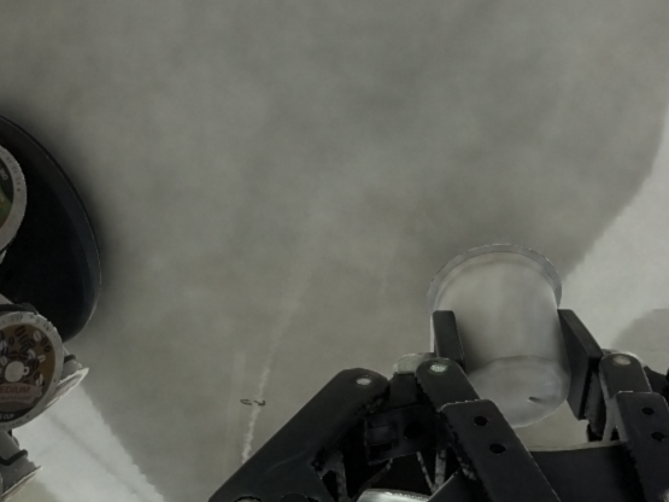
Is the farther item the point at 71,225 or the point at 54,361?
the point at 71,225

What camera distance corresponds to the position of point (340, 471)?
10.1cm

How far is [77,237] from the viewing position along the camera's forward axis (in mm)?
215

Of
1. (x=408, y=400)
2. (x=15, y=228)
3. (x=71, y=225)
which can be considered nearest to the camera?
(x=408, y=400)

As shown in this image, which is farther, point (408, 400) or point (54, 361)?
point (54, 361)

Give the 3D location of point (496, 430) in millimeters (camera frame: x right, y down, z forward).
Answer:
(30, 34, 87)

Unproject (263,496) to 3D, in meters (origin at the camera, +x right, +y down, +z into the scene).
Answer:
(-0.014, 0.042, 0.080)

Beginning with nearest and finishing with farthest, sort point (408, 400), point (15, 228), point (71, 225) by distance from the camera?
point (408, 400), point (15, 228), point (71, 225)

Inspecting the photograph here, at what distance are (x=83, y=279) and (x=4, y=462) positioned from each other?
9.3cm

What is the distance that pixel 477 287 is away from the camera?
15.6 centimetres

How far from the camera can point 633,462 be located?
0.074 m

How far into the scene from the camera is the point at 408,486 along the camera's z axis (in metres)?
0.270

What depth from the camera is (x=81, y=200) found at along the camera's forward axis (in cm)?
22.1

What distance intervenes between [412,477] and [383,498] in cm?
2.2

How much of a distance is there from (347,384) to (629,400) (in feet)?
0.210

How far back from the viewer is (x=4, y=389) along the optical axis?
0.158 metres

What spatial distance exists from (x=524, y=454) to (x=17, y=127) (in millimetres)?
238

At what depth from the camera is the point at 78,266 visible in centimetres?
22.1

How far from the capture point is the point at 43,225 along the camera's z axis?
210 mm

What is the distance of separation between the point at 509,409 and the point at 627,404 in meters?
0.059

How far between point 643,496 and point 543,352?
6.8cm

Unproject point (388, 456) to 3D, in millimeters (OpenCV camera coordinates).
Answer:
(12, 51, 117)
